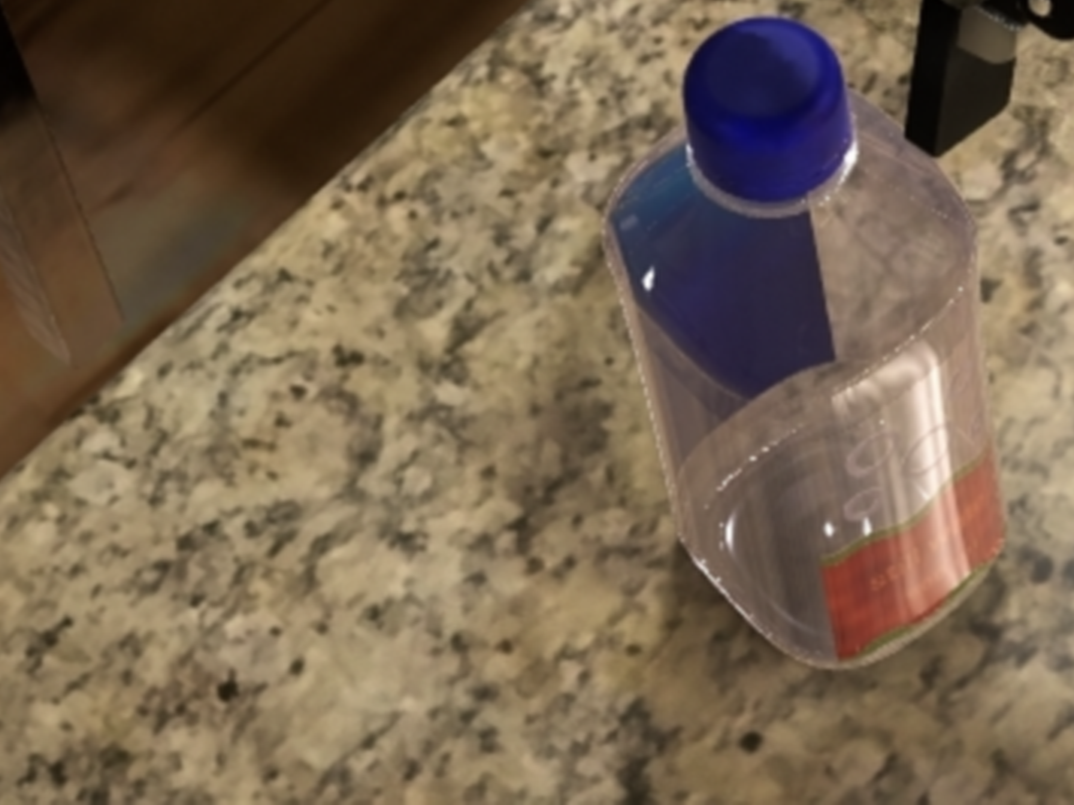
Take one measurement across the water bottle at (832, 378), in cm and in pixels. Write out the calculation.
Physical size ≈ 7.2 cm
Endpoints: (653, 424), (985, 339)
Apparent size = √((985 − 653)² + (424 − 339)²) = 343 px
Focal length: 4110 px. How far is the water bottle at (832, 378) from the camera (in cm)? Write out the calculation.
Distance from the camera = focal length × physical size / apparent size = 4110 × 7.2 / 343 = 86.3 cm
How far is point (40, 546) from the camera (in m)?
0.933
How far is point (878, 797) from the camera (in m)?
0.861
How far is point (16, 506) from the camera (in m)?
0.940
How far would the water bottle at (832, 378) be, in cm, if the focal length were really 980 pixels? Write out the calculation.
Distance from the camera = focal length × physical size / apparent size = 980 × 7.2 / 343 = 20.6 cm
